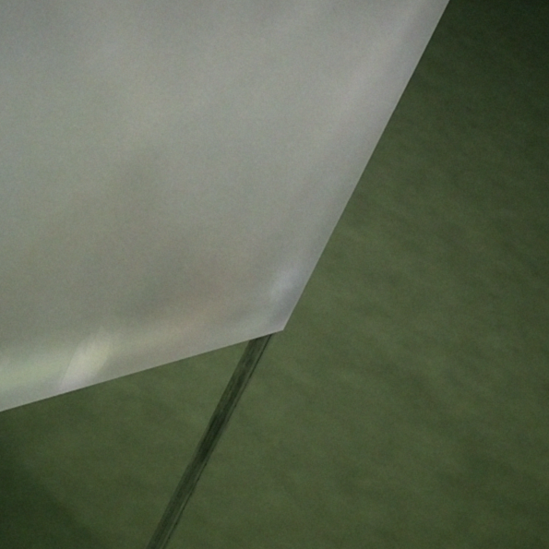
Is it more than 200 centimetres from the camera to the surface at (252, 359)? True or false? True.
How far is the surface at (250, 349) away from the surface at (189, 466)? 31 centimetres.
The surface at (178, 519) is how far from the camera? 406 centimetres.
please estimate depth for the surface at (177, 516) 404 centimetres.
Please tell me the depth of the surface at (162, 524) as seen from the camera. 406 centimetres.
